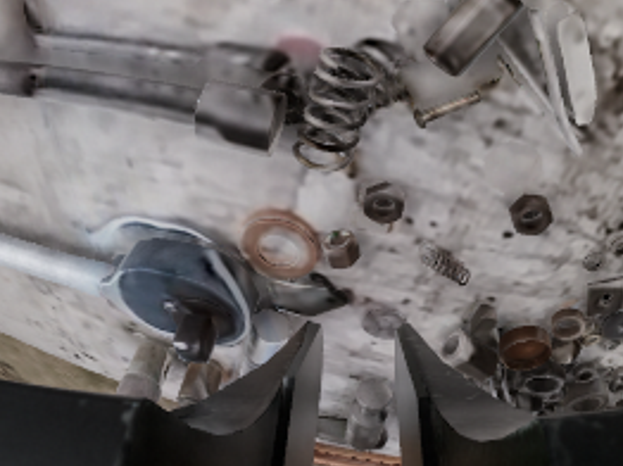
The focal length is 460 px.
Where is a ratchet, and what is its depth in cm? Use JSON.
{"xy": [167, 286], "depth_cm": 16.8}
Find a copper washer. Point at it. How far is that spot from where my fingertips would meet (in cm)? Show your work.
Where the fingertips would meet: pixel (356, 320), depth ≈ 14.1 cm
Copper washer: pixel (279, 274), depth ≈ 18.3 cm
Forward = object depth - fingertip depth = 18.3 - 14.1 = 4.2 cm
Right of the fingertips ≈ -3.2 cm
Down from the fingertips ≈ -1.3 cm
Total distance = sqrt(forward^2 + right^2 + down^2) = sqrt(4.2^2 + (-3.2)^2 + (-1.3)^2) = 5.4 cm
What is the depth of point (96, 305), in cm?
21.8
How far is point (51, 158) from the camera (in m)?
0.155
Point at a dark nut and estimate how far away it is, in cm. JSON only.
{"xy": [393, 212], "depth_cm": 15.3}
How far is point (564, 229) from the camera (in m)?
0.158
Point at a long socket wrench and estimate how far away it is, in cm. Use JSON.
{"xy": [234, 117], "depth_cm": 11.6}
